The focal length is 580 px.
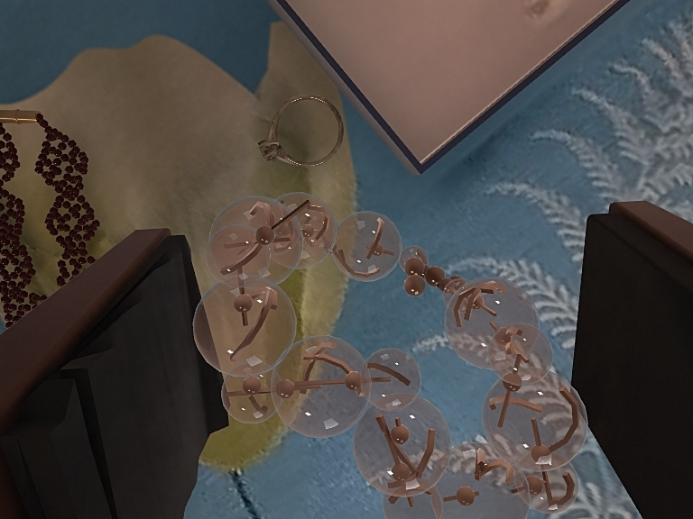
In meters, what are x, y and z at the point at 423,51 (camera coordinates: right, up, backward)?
(0.022, 0.059, -0.163)

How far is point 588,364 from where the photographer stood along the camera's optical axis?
68 mm

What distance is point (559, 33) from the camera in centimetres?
16.1

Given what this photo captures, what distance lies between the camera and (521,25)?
0.161 meters

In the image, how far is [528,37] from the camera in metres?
0.161

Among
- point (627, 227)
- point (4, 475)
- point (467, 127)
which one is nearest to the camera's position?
point (4, 475)

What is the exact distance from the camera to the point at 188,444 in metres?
0.064

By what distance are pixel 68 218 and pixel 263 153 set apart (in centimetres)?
6.2

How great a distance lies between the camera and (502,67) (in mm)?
163

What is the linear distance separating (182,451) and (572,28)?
0.153 meters

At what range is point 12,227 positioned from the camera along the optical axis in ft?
0.567

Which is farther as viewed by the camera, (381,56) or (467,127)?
(381,56)

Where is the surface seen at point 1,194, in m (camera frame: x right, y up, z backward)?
(-0.103, 0.019, -0.171)

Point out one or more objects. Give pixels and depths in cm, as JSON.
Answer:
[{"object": "dark red beaded bracelet", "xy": [21, 118], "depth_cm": 16.7}, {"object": "clear bead bracelet", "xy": [313, 390], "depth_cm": 6.4}, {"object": "silver ring", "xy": [270, 147], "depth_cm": 16.6}]

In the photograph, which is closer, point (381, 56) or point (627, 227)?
point (627, 227)

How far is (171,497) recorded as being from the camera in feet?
0.188

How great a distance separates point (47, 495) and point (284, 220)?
38 mm
